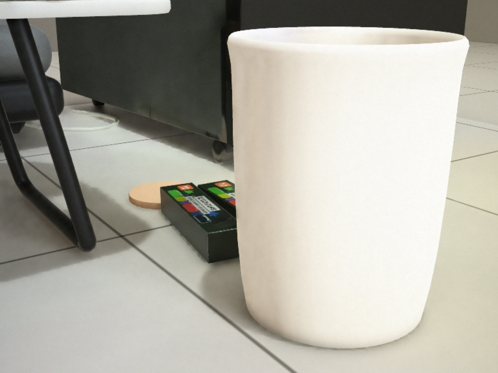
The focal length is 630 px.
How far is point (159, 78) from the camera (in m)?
1.06
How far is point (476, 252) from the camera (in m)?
0.66
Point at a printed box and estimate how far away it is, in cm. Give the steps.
Location: (177, 201)
Edge pixels: (183, 236), (219, 204)
Size in the image = sqrt((219 - 183)^2 + (236 - 204)^2) = 48 px
Actual size ≈ 5.2 cm
Depth = focal length * actual size / size in the image = 630 * 5.2 / 48 = 68.2 cm
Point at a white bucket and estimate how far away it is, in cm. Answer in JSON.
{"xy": [328, 159], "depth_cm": 42.7}
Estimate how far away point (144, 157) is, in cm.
100.7
